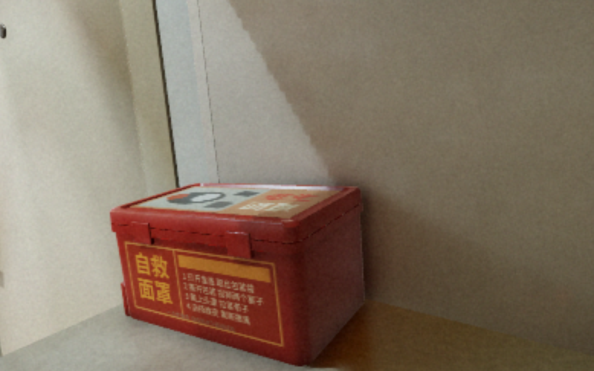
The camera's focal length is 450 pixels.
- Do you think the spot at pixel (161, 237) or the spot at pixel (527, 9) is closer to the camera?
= spot at pixel (527, 9)
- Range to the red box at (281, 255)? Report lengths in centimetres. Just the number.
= 30.2
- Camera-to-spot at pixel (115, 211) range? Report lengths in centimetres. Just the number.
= 38.0
